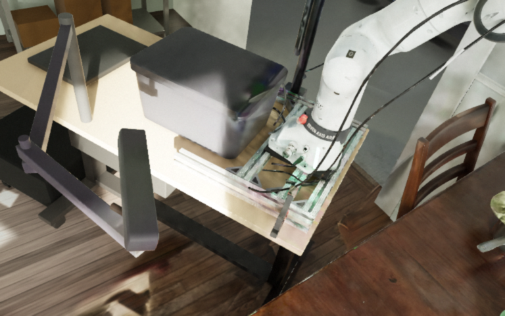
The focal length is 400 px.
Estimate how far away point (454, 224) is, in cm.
115.4
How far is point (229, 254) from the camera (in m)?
1.720
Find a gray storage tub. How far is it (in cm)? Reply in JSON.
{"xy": [231, 79], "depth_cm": 113.3}
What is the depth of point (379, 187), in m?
2.295
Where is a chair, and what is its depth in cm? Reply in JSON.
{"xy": [409, 199], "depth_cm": 120.7}
